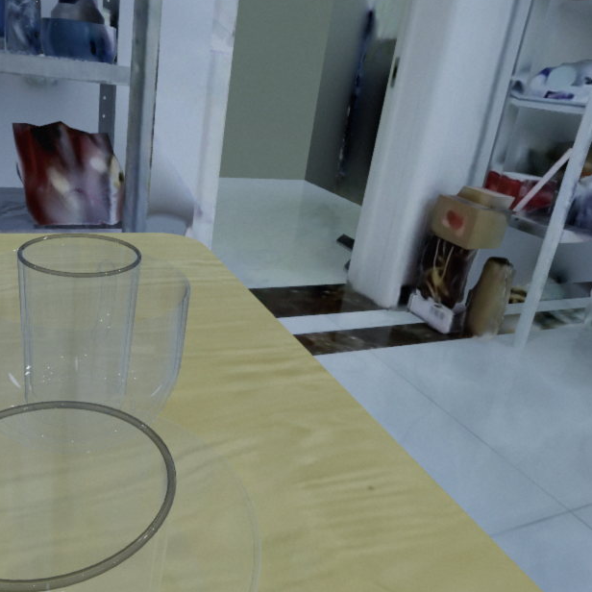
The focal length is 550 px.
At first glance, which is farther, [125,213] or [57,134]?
[125,213]

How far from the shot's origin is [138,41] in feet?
3.501

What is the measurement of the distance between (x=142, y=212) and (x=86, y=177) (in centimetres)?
14.6

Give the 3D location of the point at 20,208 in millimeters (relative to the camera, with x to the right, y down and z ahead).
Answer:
(-673, -220, 1255)

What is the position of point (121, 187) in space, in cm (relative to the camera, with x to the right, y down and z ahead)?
(-41.4, -26.1, 123.9)

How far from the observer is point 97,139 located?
114.9 cm

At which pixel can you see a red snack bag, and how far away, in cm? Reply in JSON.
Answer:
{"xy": [66, 176], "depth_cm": 114.9}

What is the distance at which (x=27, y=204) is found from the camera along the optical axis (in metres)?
1.129

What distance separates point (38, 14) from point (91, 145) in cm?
28.0

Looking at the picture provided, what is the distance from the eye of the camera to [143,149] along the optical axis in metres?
1.160

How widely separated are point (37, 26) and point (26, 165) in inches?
11.18

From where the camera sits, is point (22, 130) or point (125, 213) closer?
point (22, 130)

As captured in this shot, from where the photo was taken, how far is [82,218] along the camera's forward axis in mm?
1205

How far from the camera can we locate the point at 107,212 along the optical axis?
4.019 ft

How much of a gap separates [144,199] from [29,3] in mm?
458

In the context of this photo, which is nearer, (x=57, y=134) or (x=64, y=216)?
(x=57, y=134)

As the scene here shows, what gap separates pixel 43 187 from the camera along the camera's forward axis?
44.66 inches

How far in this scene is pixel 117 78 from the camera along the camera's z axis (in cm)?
108.8
